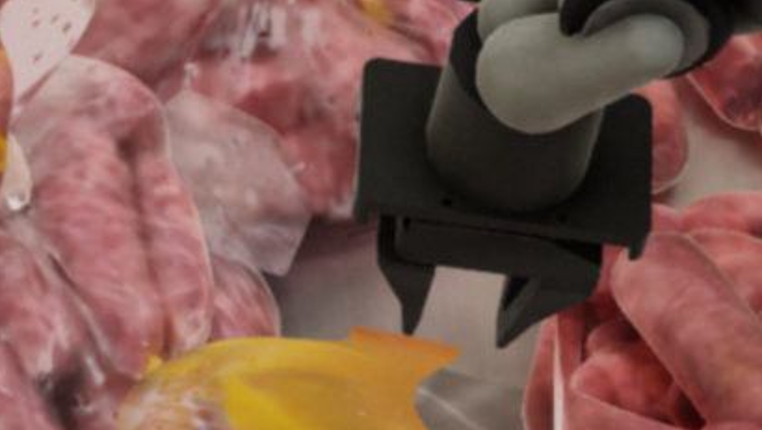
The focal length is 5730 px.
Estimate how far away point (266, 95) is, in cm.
225.0
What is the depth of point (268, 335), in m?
2.215
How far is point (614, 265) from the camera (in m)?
2.129
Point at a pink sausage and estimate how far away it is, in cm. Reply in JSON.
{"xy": [716, 337], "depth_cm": 208.7}
